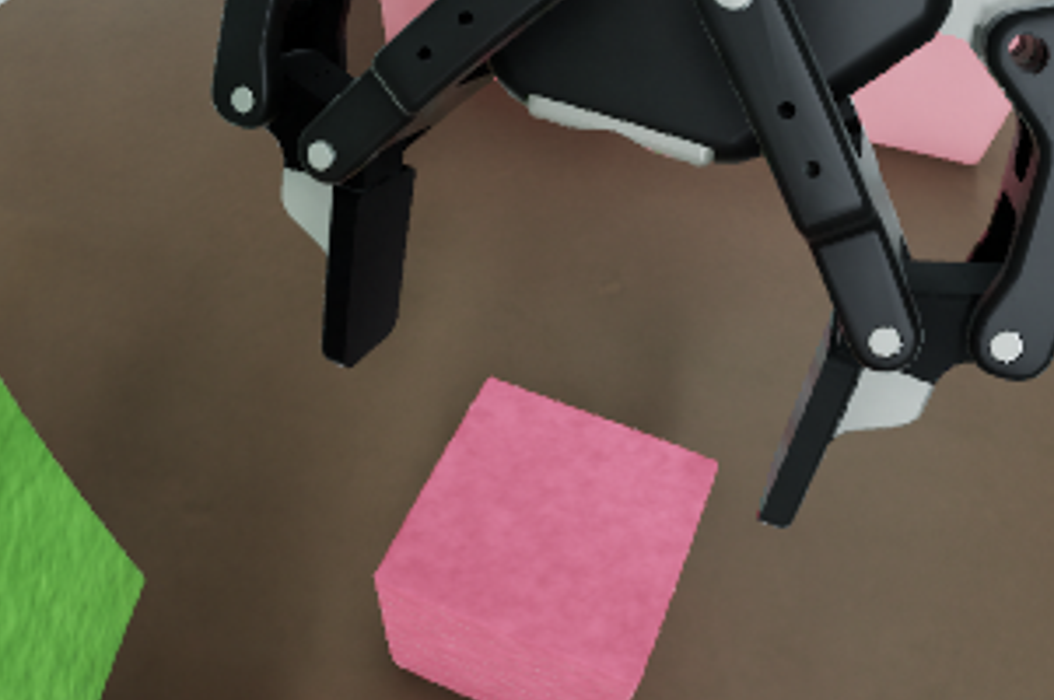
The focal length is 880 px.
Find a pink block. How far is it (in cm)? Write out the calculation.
Location: (534, 505)
Endpoints: (411, 507), (664, 608)
Size in pixels = sqrt((664 - 411)^2 + (608 - 507)^2) = 272 px
Real size: about 6.1 cm
Depth = focal length * real size / size in pixels = 880 * 6.1 / 272 = 19.7 cm
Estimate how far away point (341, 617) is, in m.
0.240
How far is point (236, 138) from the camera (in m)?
0.363
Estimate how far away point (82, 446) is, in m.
0.263
